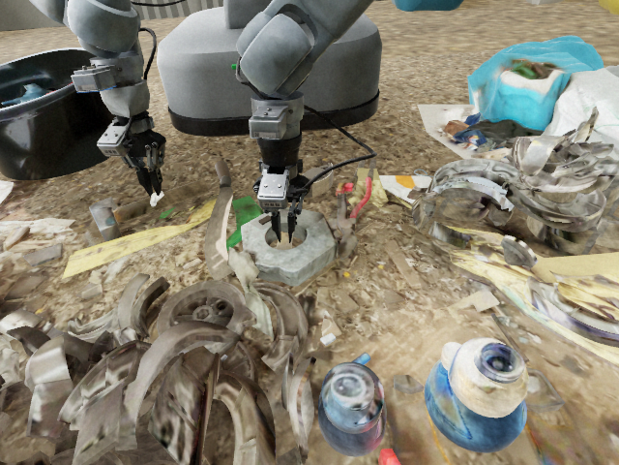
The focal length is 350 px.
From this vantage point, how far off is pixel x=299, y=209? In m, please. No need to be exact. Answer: 0.58
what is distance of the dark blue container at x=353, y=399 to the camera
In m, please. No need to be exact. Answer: 0.35
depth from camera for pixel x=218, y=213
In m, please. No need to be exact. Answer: 0.72
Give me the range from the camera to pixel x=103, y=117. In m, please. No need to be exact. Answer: 0.91
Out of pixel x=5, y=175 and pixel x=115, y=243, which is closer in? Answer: pixel x=115, y=243
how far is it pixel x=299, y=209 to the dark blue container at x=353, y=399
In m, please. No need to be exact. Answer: 0.31
